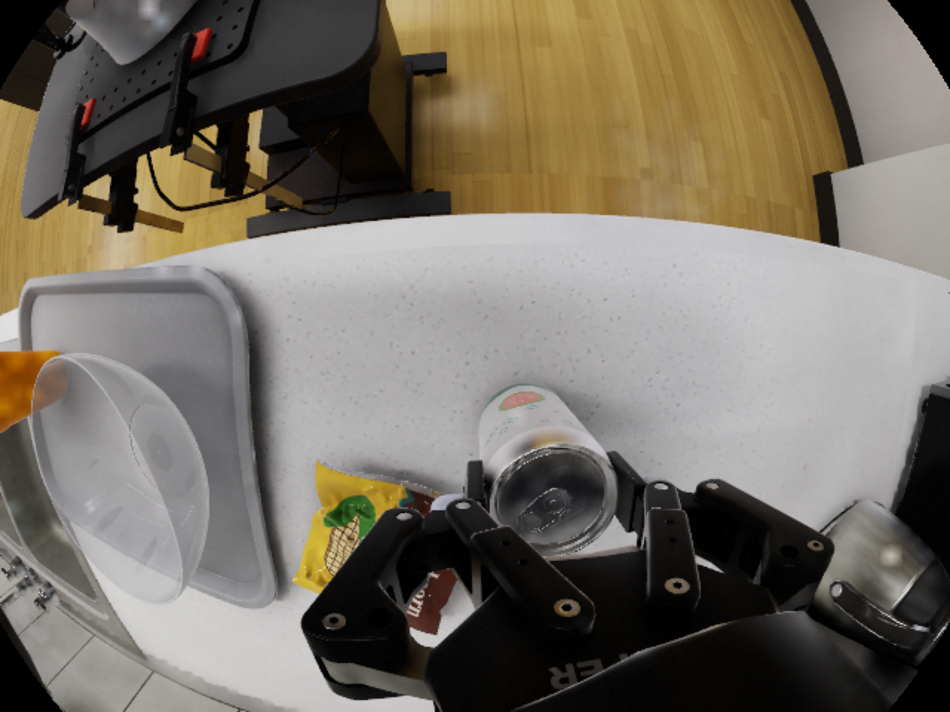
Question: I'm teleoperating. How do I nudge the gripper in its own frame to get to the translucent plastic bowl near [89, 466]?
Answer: Left 38.8 centimeters, then down 5.5 centimeters, then forward 3.7 centimeters

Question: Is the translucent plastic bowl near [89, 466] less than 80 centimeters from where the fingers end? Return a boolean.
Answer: True

